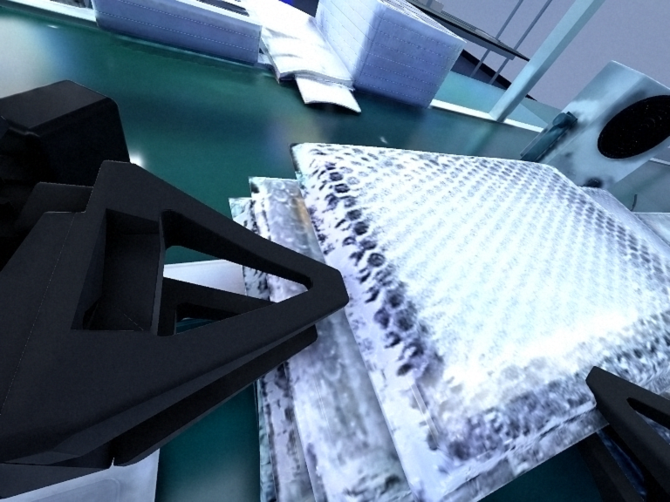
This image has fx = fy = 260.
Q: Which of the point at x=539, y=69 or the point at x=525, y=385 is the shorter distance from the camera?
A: point at x=525, y=385
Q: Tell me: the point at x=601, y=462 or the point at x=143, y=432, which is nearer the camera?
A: point at x=143, y=432
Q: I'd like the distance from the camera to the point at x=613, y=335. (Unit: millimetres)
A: 136
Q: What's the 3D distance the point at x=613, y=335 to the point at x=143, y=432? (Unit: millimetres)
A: 214
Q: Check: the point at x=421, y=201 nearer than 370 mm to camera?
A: Yes.
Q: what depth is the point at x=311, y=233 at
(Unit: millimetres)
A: 164
